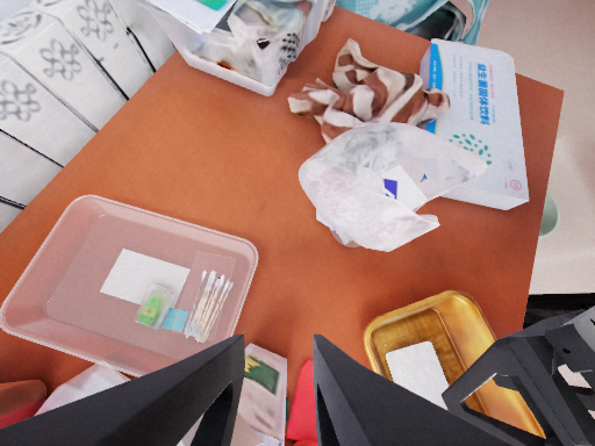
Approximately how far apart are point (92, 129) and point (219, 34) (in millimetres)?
304

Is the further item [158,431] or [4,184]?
[4,184]

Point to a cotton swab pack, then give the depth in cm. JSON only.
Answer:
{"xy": [199, 324], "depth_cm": 27.4}

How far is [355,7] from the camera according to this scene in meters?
0.702

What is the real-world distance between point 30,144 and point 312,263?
0.450m

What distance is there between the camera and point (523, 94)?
0.426m

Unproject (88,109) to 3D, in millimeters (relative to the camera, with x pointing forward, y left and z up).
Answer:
(392, 355, 193)

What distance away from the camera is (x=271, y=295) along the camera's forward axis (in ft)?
0.980

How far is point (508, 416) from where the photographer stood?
24.5cm

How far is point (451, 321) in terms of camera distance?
28.4 centimetres

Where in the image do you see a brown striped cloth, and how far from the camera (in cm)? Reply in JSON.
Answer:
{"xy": [386, 90], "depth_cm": 32.8}

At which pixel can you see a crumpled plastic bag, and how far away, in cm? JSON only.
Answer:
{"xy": [370, 216], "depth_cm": 23.6}

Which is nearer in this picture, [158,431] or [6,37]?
[158,431]

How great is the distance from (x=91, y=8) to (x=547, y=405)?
24.88 inches

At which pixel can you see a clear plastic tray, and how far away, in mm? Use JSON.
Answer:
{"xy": [84, 235], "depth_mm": 309}

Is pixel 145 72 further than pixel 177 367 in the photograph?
Yes

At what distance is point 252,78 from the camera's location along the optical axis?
0.374m

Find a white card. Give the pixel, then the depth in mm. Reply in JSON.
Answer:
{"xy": [133, 266], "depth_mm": 300}

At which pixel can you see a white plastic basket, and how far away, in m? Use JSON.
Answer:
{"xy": [220, 62], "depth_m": 0.371}

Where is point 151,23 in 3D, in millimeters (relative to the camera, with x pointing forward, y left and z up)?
(428, 271, 370)

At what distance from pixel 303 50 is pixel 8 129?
47.2cm

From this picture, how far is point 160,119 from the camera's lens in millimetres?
381

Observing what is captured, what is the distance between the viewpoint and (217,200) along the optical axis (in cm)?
33.8
